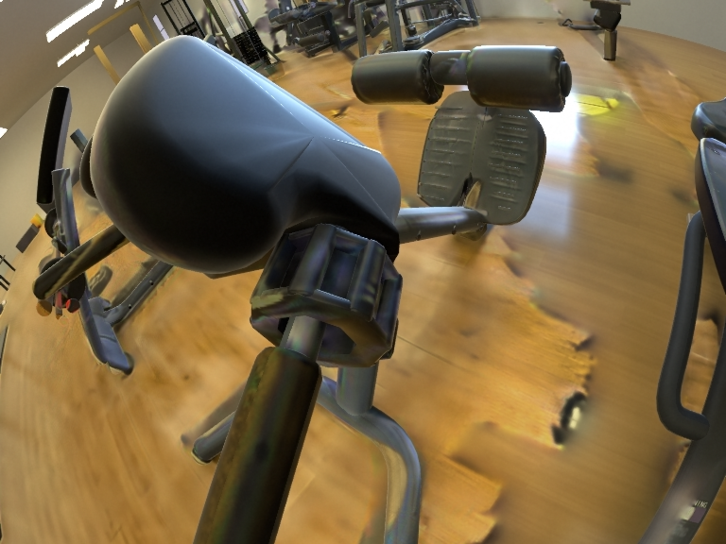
For this image, determine the depth of the spot at pixel (662,405). Answer in a sentence.
The spot at pixel (662,405) appears at a camera distance of 36.4 cm.
Measure the spot at pixel (275,199) to the spot at pixel (616,466), straight line. Answer in a sentence.
The direct distance between the spot at pixel (275,199) and the spot at pixel (616,466) works out to 76.7 cm.
Give the depth of the spot at pixel (227,172) relative to the camera. Answer in a sentence.
Measured from the camera, the spot at pixel (227,172) is 11.6 cm away.
Depth estimate for the spot at pixel (316,279), please. Answer in a sentence.
The estimated depth of the spot at pixel (316,279) from the camera is 16.8 cm.
From the camera's point of view, which is nearer: the spot at pixel (159,330) or the spot at pixel (275,199)? Answer in a sentence.
Of the spot at pixel (159,330) and the spot at pixel (275,199), the one in front from the camera's view is the spot at pixel (275,199).
Estimate the true distance between the spot at pixel (316,279) and the spot at pixel (499,541). Answer in a sentence.
A string stretched from the spot at pixel (316,279) to the spot at pixel (499,541) would measure 66.3 cm.
